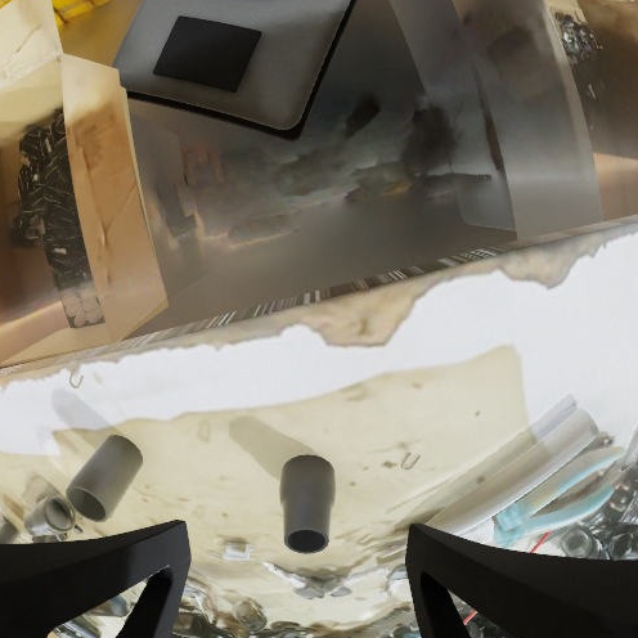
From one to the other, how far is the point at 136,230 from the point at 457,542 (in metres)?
0.417

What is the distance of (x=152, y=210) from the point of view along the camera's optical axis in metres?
0.625

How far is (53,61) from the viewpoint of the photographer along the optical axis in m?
0.324

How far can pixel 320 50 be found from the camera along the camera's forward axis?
2.018 ft

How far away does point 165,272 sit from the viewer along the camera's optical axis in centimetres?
64.4

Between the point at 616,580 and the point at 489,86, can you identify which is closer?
the point at 616,580

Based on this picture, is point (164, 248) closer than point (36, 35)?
No

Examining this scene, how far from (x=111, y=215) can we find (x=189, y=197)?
0.514 meters

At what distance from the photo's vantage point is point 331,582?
0.635 feet

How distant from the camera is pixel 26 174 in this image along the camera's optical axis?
501 millimetres

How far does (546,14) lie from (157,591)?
556mm

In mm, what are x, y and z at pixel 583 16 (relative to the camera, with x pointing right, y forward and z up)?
(525, 410, 576)

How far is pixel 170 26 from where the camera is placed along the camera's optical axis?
572 mm

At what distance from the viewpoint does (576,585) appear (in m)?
0.030

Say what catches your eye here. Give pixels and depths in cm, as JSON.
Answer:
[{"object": "dark grey fitting", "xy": [302, 495], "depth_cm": 14.1}, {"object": "pliers", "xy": [515, 515], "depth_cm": 16.9}]

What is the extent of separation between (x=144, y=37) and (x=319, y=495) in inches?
35.18

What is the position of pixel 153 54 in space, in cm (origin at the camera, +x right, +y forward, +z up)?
(-35.4, 59.1, 56.1)

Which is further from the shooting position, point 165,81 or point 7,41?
point 165,81
